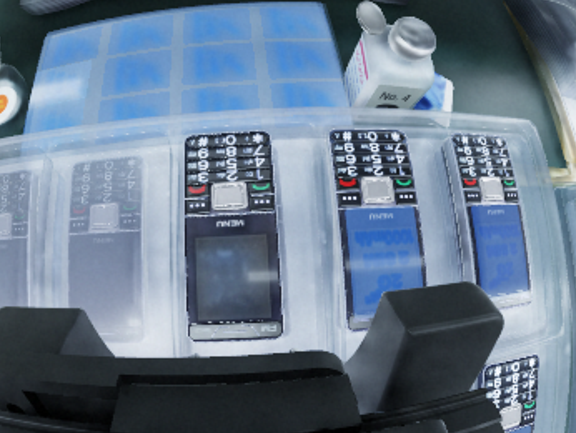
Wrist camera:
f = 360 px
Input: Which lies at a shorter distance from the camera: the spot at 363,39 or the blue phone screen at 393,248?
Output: The blue phone screen at 393,248
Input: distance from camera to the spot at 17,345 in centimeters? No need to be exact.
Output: 4 cm
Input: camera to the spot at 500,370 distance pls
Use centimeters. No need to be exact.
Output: 19 cm
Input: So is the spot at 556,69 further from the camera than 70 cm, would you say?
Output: No
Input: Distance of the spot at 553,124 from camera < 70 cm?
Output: Yes
